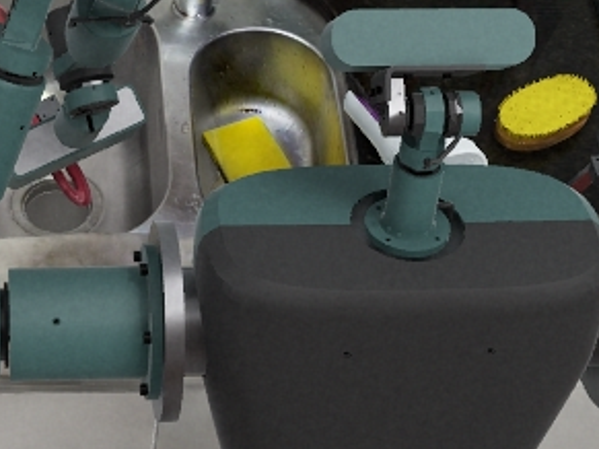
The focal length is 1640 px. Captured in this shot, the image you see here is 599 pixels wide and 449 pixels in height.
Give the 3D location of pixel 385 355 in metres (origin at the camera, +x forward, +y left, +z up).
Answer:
(1.297, -0.067, -0.102)

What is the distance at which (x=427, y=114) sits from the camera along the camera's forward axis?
124.1 cm

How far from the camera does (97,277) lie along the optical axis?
52.06 inches

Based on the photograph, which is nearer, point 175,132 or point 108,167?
point 175,132

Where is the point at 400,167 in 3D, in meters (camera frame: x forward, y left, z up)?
(1.288, -0.078, 0.044)

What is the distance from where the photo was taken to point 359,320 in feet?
4.163

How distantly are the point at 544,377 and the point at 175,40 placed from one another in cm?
82.1

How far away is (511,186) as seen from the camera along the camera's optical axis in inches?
54.42

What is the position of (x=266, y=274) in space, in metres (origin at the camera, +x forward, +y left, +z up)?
(1.263, 0.025, -0.039)

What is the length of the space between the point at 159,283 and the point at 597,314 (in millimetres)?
347

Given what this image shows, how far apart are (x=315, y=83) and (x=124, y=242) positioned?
1.339 ft

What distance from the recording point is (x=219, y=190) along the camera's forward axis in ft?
4.403

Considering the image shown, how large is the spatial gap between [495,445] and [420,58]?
0.350 meters

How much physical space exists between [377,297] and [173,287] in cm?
15.8

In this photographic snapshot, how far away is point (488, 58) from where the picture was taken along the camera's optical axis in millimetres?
1250

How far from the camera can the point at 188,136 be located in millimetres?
1909

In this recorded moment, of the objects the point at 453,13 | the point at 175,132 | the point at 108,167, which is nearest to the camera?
the point at 453,13

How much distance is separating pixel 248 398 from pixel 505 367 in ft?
0.673

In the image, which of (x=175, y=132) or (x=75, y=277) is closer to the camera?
(x=75, y=277)

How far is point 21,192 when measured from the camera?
6.755 ft

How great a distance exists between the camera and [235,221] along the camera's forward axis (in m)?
1.307

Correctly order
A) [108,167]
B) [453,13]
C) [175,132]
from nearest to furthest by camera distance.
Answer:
1. [453,13]
2. [175,132]
3. [108,167]
